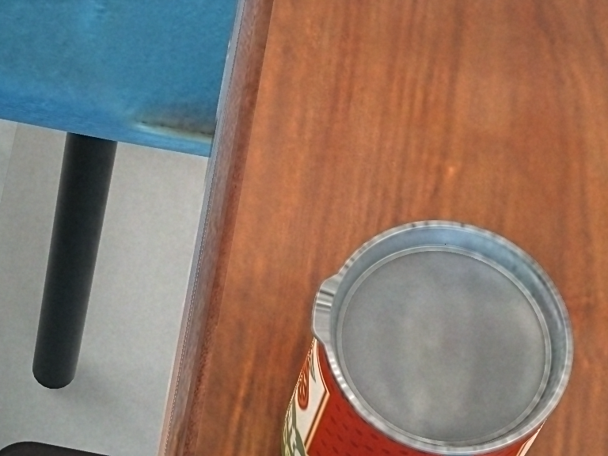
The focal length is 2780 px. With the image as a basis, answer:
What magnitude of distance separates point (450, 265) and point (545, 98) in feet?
0.430

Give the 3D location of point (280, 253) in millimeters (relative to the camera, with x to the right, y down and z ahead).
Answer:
(-7, 8, 815)

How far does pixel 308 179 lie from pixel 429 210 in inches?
1.47

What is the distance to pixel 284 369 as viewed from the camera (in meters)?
0.799

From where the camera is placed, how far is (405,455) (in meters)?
0.711

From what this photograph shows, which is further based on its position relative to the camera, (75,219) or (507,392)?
(75,219)

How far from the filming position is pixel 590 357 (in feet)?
2.672

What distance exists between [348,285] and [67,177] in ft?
1.975

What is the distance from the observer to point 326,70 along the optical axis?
84.4 cm

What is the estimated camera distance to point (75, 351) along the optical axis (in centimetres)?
149.4

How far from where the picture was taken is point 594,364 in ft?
2.669

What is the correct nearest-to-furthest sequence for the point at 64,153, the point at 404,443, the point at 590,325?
the point at 404,443 → the point at 590,325 → the point at 64,153

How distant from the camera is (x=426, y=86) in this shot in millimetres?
847

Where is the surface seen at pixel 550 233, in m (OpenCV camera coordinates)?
(0.074, 0.002, 0.831)

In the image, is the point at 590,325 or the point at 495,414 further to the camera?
the point at 590,325

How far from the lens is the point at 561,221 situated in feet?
2.733

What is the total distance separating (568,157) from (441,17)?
60 mm

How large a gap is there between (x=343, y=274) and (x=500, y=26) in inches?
6.49

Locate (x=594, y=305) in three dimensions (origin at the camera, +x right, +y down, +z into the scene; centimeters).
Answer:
(8.6, 2.3, 82.2)

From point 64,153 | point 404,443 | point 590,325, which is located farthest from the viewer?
point 64,153

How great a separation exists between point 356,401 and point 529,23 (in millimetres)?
197

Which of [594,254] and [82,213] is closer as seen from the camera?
[594,254]

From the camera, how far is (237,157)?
828 mm
